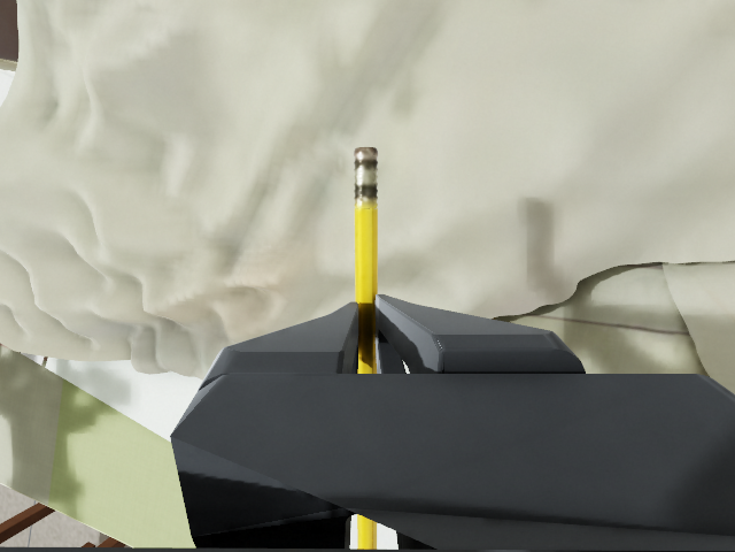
How far does pixel 99,275 lie from the point of view of this shot (centimeters)? Roughly is fine. Number only. 29
Camera distance of pixel 487,168 (centimeters)? Roughly is fine. Number only. 19
distance from pixel 487,168 to pixel 99,275 (centimeters)? Roughly is fine. Number only. 30
Tell me if pixel 340,125 is beyond 10 cm from the camera. True or false? True
At what distance from the camera does pixel 15,107 appear (centimeters)? Roughly is fine. Number only. 28
